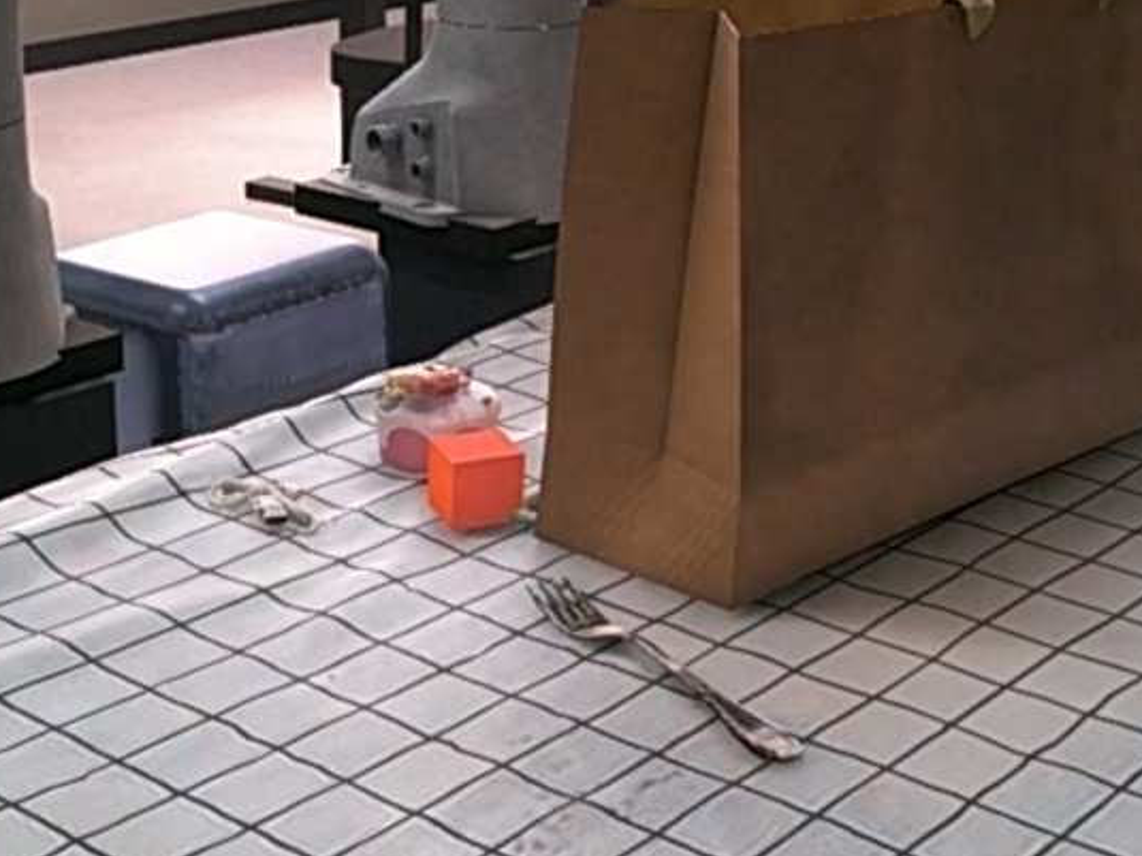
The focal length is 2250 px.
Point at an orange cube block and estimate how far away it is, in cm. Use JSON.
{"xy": [470, 483], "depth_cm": 109.6}
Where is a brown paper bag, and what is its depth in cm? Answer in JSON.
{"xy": [812, 282], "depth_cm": 100.1}
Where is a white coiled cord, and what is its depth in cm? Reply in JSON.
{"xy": [270, 504], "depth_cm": 110.1}
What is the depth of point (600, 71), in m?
1.007
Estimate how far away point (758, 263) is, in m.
0.971
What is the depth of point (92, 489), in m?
1.144
